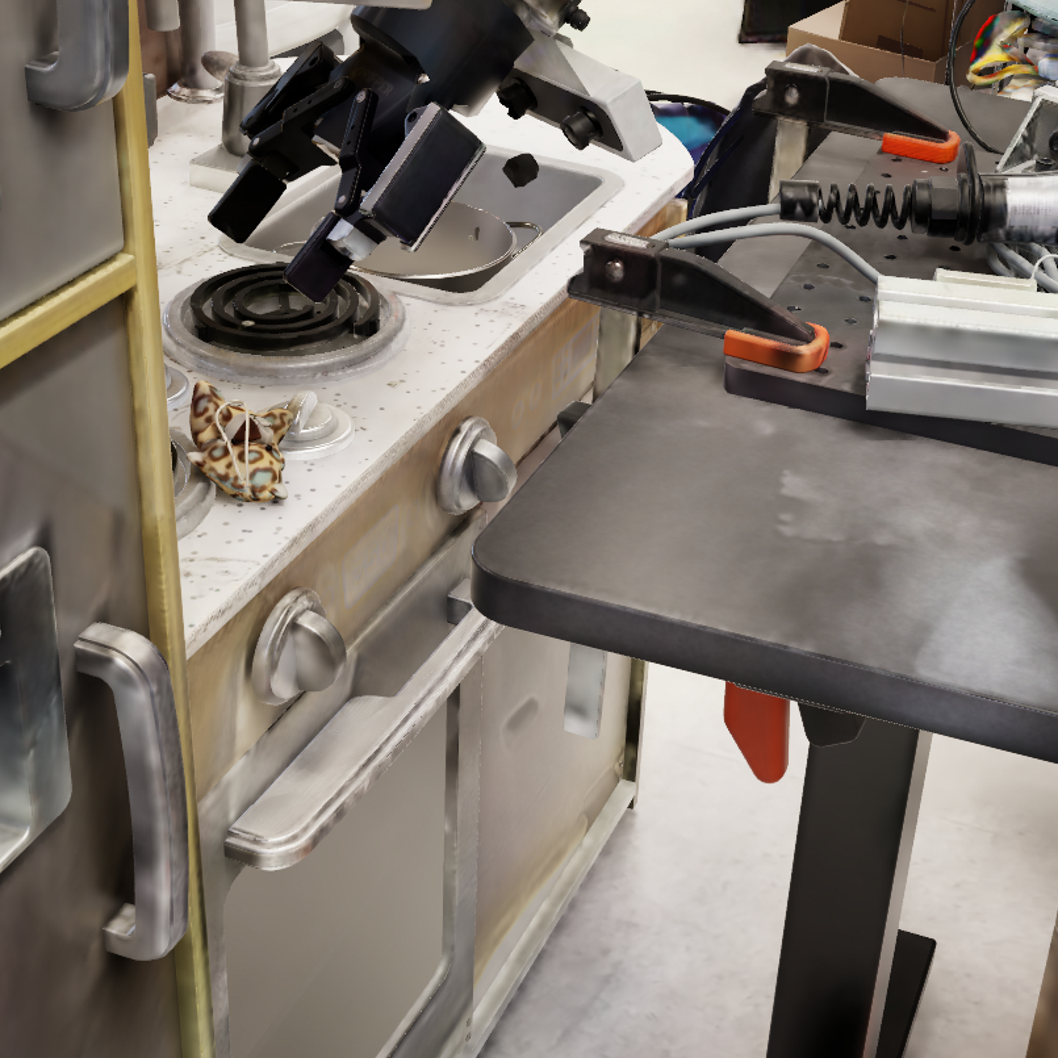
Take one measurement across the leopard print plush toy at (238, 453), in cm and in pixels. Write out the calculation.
Real size ≈ 4.7 cm
Endpoints: (235, 499), (242, 400)
Size in the image = √((242 - 235)² + (499 - 400)²) = 99 px
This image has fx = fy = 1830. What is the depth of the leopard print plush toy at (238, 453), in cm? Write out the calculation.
Depth = focal length × real size / size in the image = 1830 × 4.7 / 99 = 86.9 cm
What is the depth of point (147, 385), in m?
0.70
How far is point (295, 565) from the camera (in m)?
0.87
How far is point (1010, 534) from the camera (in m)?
0.65
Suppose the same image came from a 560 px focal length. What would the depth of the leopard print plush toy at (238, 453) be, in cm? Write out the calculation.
Depth = focal length × real size / size in the image = 560 × 4.7 / 99 = 26.6 cm
